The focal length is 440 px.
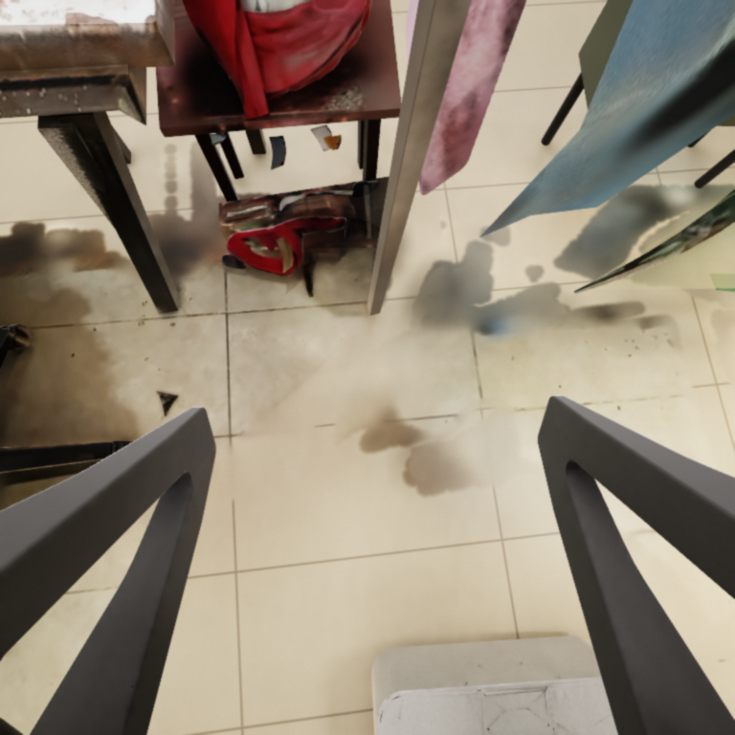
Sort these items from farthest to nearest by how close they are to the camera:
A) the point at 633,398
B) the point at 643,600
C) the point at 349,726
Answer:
the point at 633,398 > the point at 349,726 > the point at 643,600

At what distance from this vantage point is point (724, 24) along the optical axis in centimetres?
32.2

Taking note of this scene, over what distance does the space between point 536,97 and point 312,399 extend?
1.15 m

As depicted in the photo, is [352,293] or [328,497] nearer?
[328,497]

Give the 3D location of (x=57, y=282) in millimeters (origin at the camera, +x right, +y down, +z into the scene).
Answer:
(-830, -227, 1168)

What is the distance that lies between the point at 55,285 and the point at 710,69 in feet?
4.53

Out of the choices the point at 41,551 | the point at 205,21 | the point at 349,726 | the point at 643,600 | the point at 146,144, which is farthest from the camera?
the point at 146,144

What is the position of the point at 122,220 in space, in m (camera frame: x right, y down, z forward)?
(-0.392, -0.236, 0.699)

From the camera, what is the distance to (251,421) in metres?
1.11

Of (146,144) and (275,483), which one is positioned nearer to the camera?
(275,483)

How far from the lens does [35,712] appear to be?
0.96 m

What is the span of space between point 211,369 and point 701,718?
115.8 centimetres

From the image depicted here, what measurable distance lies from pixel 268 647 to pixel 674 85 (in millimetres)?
1186

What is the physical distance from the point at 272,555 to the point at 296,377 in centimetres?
43.5

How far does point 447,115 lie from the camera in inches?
18.44

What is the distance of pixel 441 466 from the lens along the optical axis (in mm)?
1097

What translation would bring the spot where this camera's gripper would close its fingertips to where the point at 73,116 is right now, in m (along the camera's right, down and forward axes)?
(-0.329, -0.292, 0.382)

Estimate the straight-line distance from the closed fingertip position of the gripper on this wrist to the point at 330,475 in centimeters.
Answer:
101.9

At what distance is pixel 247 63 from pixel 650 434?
120.8 centimetres

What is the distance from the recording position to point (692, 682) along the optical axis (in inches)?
2.80

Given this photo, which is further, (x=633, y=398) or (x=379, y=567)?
(x=633, y=398)

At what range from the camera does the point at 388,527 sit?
1.06m

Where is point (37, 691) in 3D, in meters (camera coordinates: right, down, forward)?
(-0.731, 0.718, 0.965)

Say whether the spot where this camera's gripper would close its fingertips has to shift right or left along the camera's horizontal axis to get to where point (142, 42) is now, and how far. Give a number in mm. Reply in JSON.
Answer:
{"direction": "left", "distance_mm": 232}

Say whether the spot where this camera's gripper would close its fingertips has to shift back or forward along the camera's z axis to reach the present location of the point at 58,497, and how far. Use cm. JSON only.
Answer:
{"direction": "back", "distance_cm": 4.2}

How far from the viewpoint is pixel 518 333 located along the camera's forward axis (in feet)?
3.87

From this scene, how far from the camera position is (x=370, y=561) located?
3.427 feet
